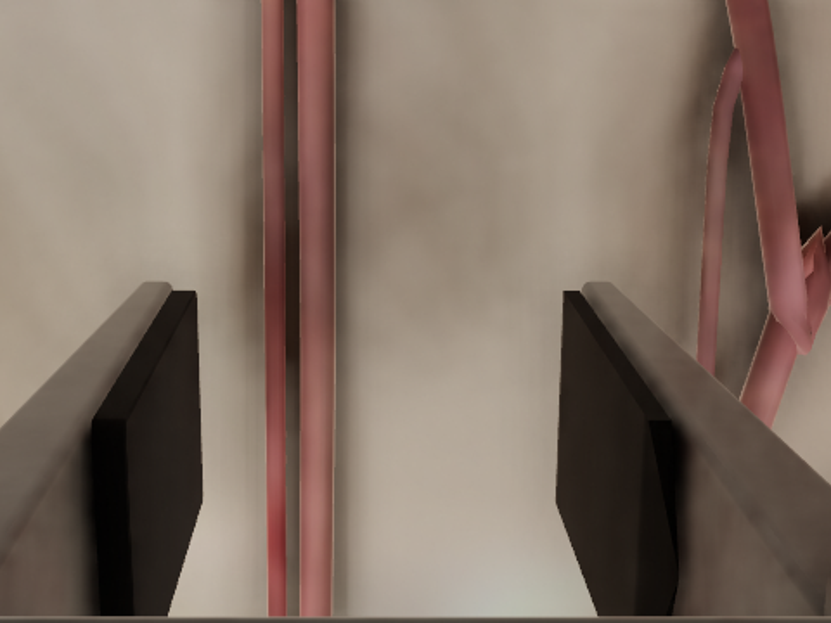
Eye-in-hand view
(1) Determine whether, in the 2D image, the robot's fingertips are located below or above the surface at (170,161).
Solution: Below.
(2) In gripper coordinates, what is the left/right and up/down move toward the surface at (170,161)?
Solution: Left 27 millimeters, up 28 millimeters.
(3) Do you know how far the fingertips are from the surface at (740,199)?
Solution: About 58 millimeters.
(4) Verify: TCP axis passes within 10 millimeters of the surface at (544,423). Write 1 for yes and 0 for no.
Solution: 0
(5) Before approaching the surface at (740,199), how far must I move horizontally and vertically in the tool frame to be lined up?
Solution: Right 50 millimeters, up 22 millimeters.
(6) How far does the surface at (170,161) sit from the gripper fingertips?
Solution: About 42 millimeters.
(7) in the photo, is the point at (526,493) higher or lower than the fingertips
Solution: Lower.
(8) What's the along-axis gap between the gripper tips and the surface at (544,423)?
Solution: About 21 millimeters.
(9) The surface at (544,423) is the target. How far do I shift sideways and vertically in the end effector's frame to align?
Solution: Right 24 millimeters, down 10 millimeters.
